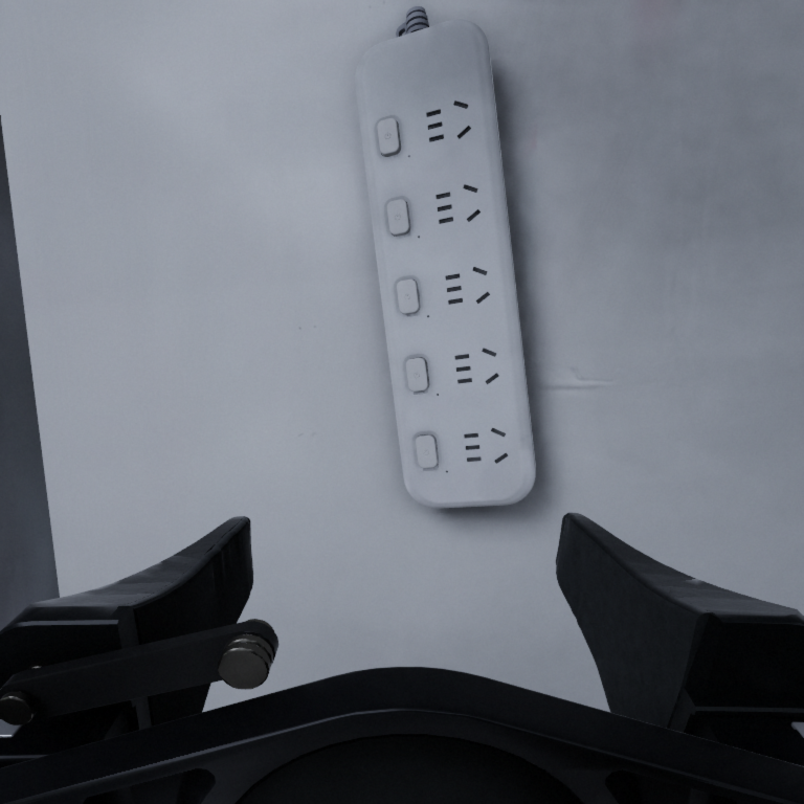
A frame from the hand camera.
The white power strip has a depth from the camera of 256 mm.
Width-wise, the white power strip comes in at 72 mm.
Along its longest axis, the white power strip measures 266 mm.
